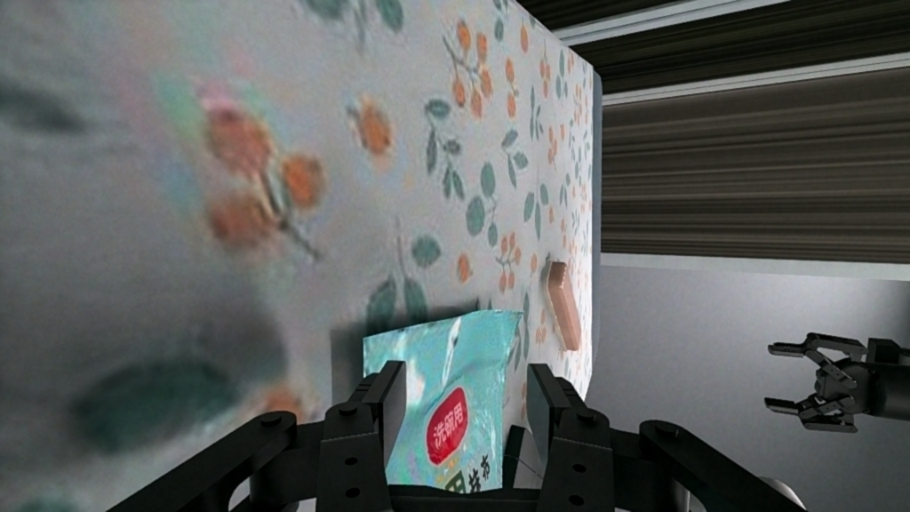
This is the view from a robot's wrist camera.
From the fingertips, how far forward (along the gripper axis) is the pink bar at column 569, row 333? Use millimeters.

411

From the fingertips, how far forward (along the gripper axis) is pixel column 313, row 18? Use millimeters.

18

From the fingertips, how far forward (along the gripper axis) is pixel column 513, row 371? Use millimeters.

244

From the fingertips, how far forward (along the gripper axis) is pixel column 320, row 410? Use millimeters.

15

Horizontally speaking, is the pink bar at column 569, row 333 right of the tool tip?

Yes

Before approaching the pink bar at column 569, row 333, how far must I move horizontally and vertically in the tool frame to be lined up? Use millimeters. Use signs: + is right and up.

[148, -101]

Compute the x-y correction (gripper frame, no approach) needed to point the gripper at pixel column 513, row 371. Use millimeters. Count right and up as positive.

[47, -91]

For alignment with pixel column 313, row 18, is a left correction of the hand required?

Yes

